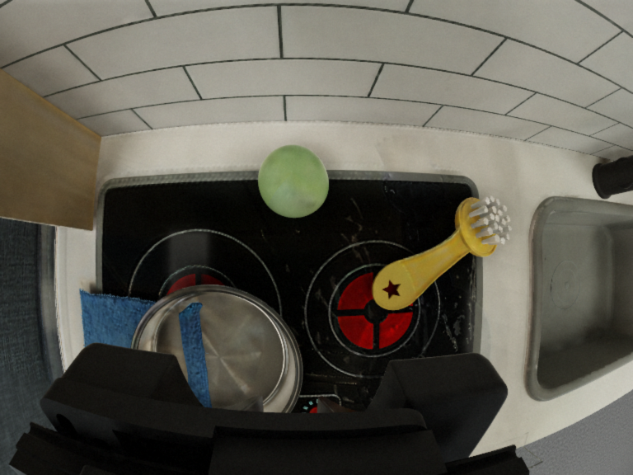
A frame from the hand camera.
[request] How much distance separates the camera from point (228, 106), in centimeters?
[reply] 17.8 centimeters.
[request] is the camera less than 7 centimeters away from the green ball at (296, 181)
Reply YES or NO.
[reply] NO.
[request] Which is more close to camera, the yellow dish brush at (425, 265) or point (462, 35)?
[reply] Point (462, 35) is in front.
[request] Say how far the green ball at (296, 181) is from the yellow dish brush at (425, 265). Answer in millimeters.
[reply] It comes to 98 millimeters.
